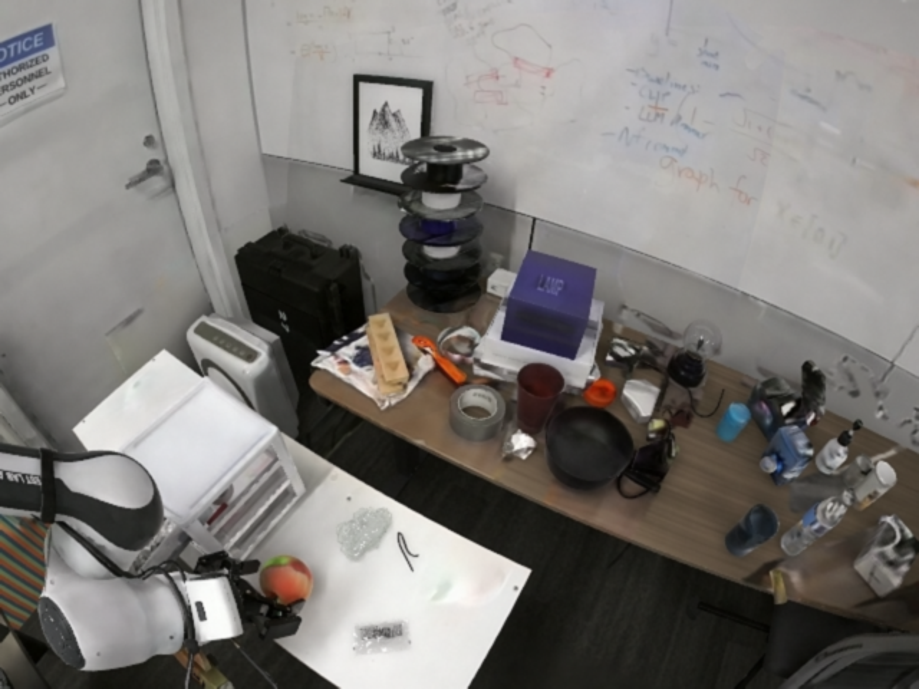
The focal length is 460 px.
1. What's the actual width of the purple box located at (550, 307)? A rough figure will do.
Maybe 15 centimeters.
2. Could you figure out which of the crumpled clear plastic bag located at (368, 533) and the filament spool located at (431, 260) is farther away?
I'd go with the filament spool.
